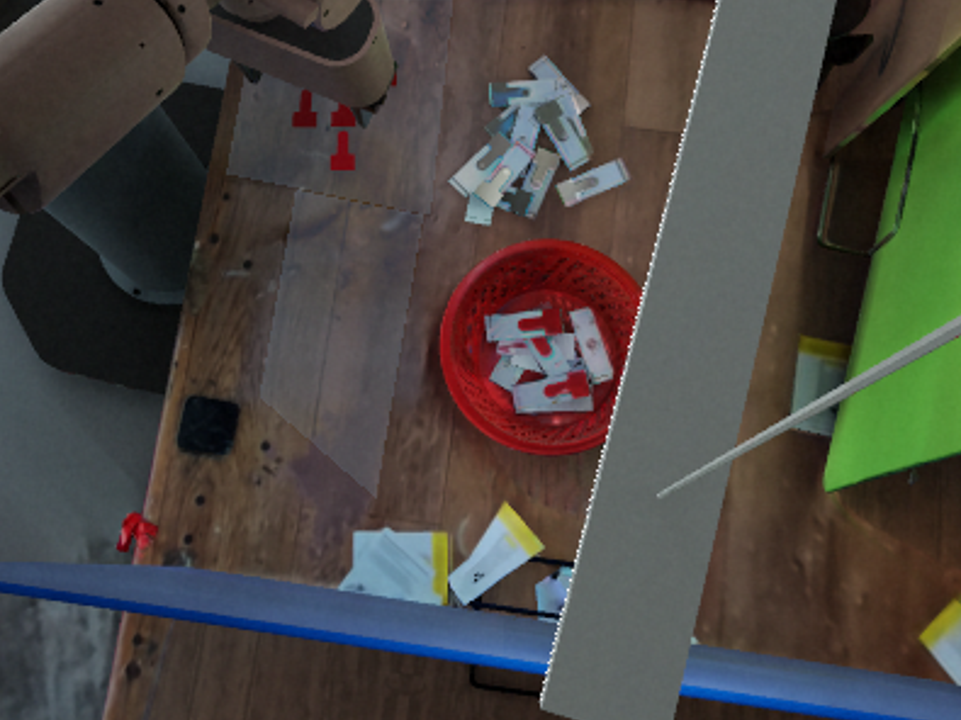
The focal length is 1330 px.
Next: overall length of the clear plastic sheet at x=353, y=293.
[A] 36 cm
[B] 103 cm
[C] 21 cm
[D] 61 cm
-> C
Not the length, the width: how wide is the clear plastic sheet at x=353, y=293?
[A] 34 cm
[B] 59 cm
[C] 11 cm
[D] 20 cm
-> C
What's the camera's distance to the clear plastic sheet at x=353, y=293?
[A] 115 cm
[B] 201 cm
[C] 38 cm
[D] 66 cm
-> A
